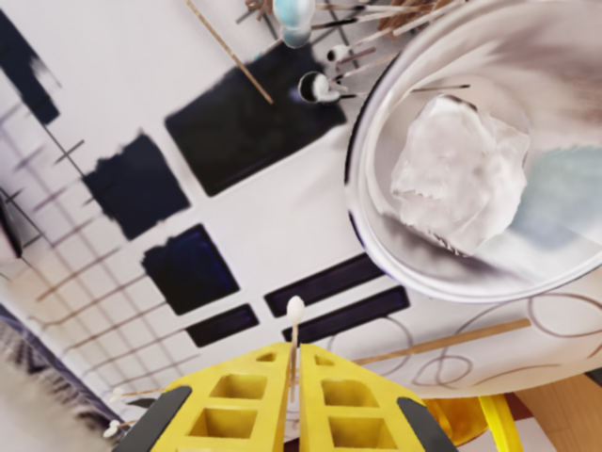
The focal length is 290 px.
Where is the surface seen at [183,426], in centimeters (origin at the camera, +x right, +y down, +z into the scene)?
(-2.1, 3.6, 5.1)

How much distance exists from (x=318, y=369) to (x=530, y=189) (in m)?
0.101

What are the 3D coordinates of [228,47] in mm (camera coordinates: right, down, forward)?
(-27, -66, 106)

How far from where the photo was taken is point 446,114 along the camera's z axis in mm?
71

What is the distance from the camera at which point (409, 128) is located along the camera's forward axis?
0.271 feet

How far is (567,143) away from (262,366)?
119mm

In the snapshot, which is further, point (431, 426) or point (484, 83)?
point (484, 83)

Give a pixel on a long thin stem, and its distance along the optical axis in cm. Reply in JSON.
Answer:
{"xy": [221, 41], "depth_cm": 10.5}

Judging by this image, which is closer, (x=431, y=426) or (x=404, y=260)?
(x=431, y=426)

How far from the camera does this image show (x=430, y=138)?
0.075 meters

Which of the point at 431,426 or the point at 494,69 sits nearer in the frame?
the point at 431,426

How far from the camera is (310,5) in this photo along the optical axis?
0.072 metres

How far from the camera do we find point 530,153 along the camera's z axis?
0.351 feet

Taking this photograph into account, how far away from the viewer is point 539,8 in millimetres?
66

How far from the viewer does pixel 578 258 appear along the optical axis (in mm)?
85

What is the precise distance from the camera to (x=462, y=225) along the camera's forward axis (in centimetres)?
9.4

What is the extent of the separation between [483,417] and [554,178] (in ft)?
1.060

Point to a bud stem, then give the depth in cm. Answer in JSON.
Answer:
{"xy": [294, 305], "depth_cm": 7.8}
